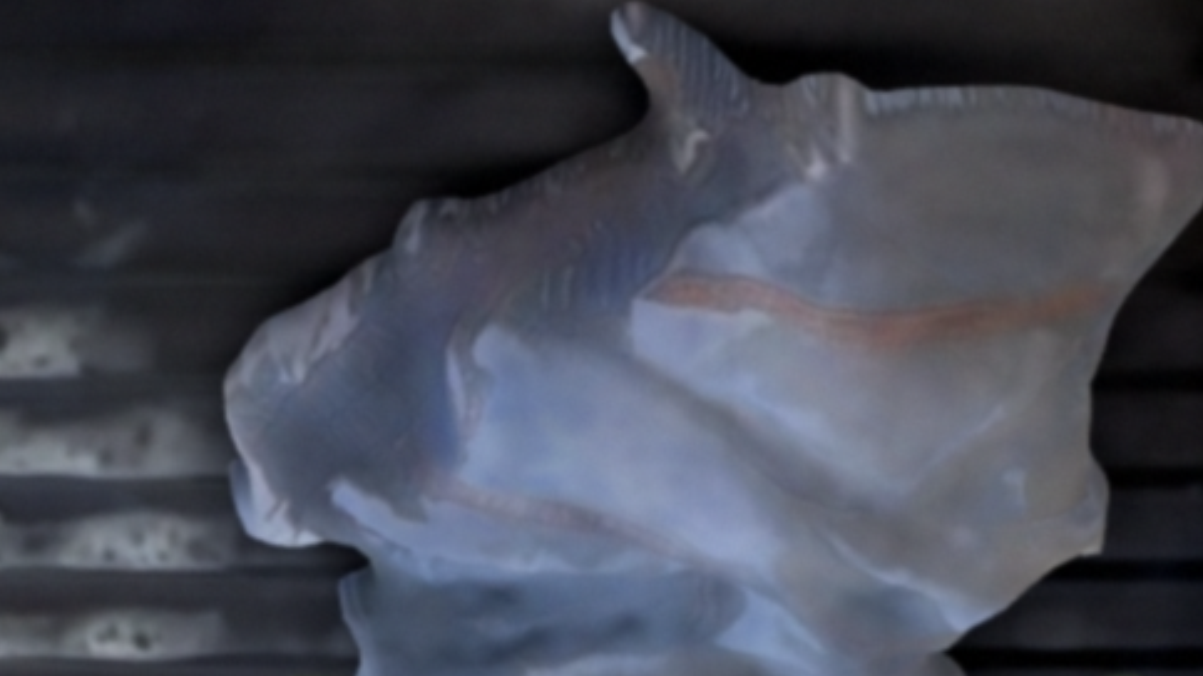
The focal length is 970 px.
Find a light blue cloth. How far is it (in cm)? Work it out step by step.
Pixel: (667, 533)
Edge pixels: (241, 350), (1103, 535)
Size in pixels = sqrt((1103 - 241)**2 + (535 - 350)**2) = 882 px
Real size ~ 15.4 cm
Distance from the camera = focal length * real size / size in pixels = 970 * 15.4 / 882 = 16.9 cm
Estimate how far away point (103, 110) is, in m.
0.18
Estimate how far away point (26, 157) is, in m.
0.18
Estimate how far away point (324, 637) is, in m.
0.20
